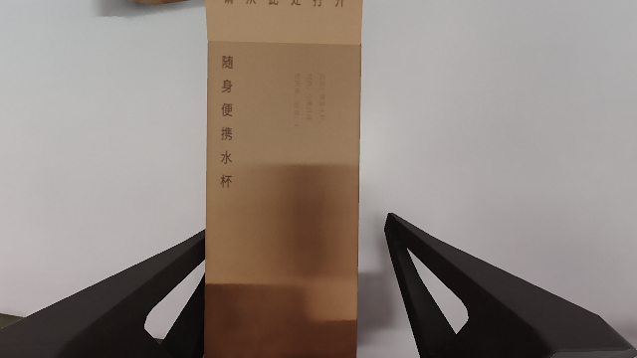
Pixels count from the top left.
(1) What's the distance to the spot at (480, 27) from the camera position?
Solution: 14.3 cm
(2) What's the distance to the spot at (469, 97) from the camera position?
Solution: 14.3 cm
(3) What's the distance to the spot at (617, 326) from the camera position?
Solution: 14.7 cm
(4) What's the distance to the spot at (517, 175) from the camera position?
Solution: 14.5 cm
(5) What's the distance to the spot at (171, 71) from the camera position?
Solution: 14.0 cm
